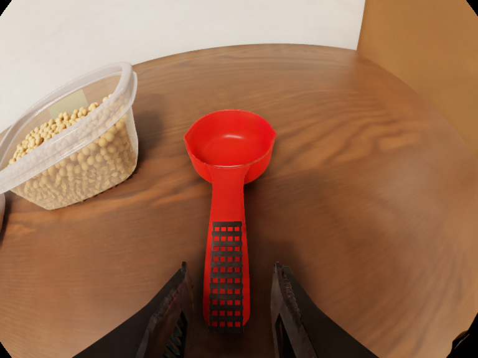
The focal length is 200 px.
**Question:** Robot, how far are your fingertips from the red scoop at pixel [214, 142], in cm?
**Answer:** 11.6cm, roughly.

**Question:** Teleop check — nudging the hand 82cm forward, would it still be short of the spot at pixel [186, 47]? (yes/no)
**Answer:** no

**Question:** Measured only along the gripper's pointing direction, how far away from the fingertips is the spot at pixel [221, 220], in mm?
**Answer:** 19mm in the pointing direction.

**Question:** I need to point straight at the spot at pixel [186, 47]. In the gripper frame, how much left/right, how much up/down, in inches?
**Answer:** The gripper should go 4.1in left and 7.7in up.

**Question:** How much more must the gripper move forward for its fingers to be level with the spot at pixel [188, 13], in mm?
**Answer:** Around 320mm forward.

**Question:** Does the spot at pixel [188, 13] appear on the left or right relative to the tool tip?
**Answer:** Looks like left.

